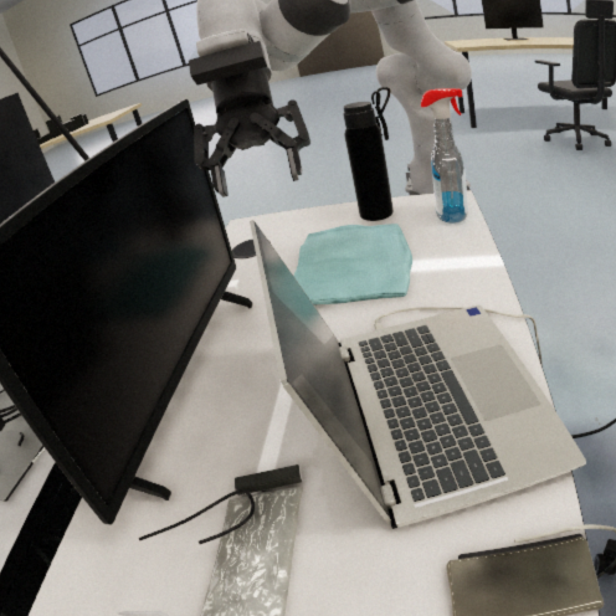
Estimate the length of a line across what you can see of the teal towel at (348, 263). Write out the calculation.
Physical size ≈ 21.5 cm
Edges: (297, 265), (412, 262)
Apparent size = √((412 - 297)² + (265 - 262)²) = 115 px
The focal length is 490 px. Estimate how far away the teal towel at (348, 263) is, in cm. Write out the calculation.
Depth = focal length · physical size / apparent size = 490 · 21.5 / 115 = 91.6 cm
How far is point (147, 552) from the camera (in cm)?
53.0
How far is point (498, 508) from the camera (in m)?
0.458
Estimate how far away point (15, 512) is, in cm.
61.5
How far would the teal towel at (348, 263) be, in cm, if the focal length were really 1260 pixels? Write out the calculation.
Depth = focal length · physical size / apparent size = 1260 · 21.5 / 115 = 235.6 cm
